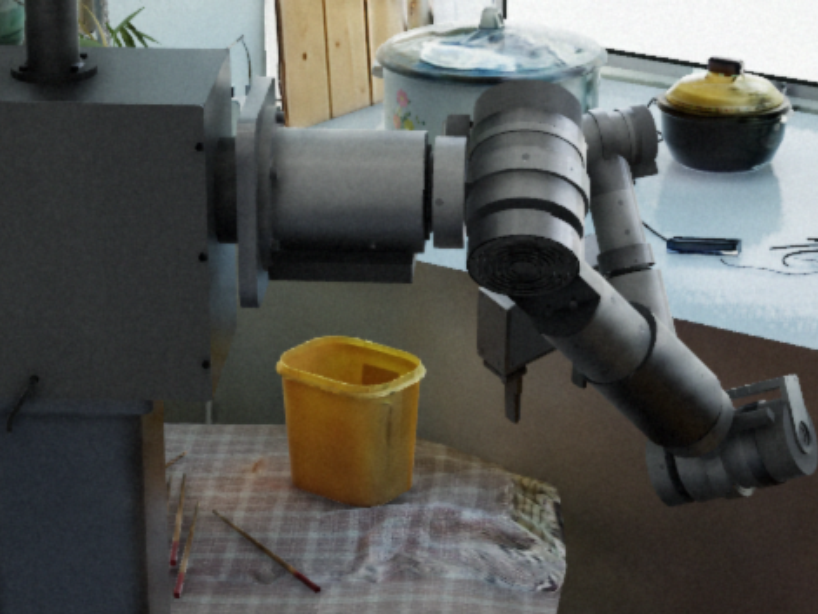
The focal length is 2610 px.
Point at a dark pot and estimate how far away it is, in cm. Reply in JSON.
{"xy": [695, 131], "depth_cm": 324.7}
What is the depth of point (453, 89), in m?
3.14
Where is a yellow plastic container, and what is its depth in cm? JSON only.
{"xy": [324, 380], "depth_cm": 276.0}
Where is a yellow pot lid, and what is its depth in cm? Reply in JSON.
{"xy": [731, 93], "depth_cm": 324.8}
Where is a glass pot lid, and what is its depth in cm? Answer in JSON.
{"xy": [503, 56], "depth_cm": 316.3}
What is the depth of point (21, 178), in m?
2.09
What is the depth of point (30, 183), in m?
2.10
